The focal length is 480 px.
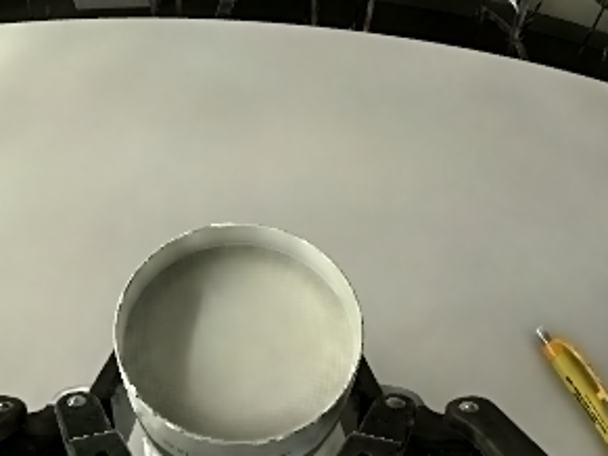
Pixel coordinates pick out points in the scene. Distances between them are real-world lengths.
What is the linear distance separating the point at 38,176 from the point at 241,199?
13.9 centimetres

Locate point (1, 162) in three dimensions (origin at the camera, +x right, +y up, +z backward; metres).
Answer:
(-0.213, 0.047, -0.285)

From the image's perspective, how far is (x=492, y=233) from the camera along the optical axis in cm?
28.9

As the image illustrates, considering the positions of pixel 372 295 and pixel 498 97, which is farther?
pixel 498 97

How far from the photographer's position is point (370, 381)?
0.13 metres

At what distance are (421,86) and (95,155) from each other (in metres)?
0.27

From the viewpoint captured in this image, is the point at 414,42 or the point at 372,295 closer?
the point at 372,295

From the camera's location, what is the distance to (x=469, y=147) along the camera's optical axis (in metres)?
0.34

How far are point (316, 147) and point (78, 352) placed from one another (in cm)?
20.0

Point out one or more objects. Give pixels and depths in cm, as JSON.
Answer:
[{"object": "white paper cup", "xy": [209, 402], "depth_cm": 10.7}]

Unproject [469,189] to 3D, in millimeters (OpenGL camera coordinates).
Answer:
(113, 26, -312)

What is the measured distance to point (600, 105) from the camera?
415 millimetres

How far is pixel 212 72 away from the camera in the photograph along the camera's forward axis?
1.210 feet

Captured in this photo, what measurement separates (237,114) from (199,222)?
104mm

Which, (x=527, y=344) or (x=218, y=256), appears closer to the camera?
(x=218, y=256)

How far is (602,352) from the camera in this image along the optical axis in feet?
0.79

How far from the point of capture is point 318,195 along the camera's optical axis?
293mm

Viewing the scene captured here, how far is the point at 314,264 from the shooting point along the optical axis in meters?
0.13
